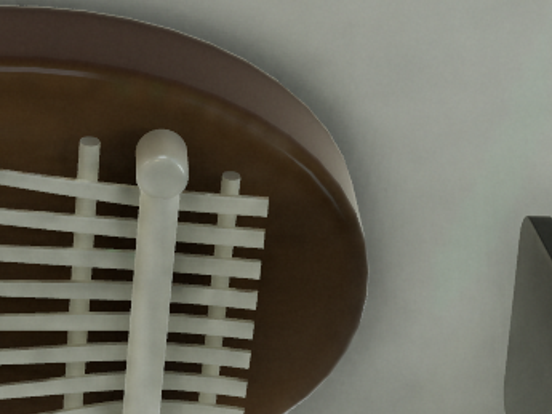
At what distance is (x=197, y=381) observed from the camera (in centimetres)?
18.5

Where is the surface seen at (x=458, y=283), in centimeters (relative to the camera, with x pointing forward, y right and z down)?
(20.5, 2.0, 0.9)

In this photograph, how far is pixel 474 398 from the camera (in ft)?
0.699

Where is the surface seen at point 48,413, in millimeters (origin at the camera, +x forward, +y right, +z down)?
(185, -23, 21)

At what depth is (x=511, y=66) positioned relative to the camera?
191mm

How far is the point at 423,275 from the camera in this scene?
0.204 m

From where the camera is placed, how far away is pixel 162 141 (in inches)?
6.70

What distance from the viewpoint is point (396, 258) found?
202 millimetres

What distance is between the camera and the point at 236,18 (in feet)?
0.611

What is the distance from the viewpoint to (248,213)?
175 millimetres

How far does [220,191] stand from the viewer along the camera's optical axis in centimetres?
17.7

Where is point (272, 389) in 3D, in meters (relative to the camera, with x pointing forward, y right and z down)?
(0.189, 0.000, 0.019)
